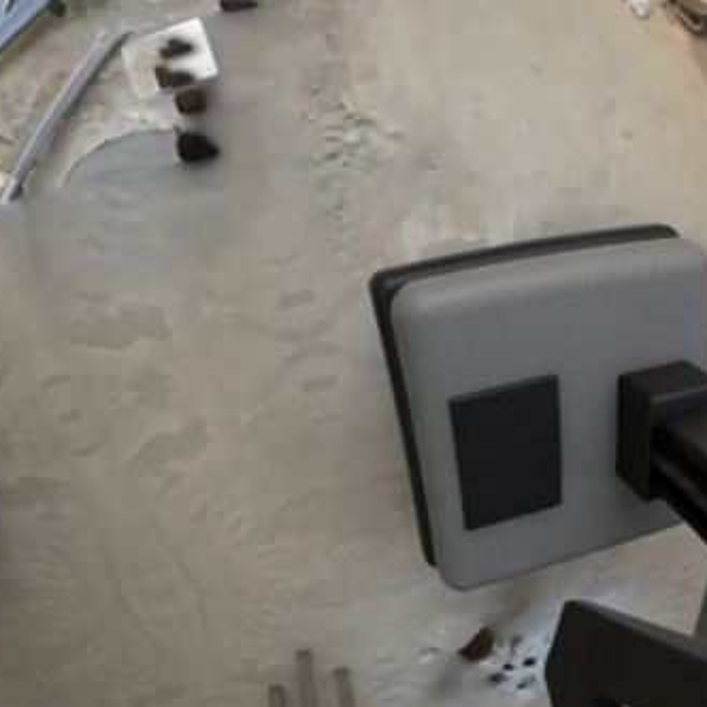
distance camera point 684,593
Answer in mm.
Its depth is about 1190 mm.

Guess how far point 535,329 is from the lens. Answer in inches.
27.1 in.

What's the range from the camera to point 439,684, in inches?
Somewhere near 44.4 in.

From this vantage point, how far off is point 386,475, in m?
The depth is 0.949 m.

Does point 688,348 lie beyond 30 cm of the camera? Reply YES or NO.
YES

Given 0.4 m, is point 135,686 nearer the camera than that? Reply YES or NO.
NO

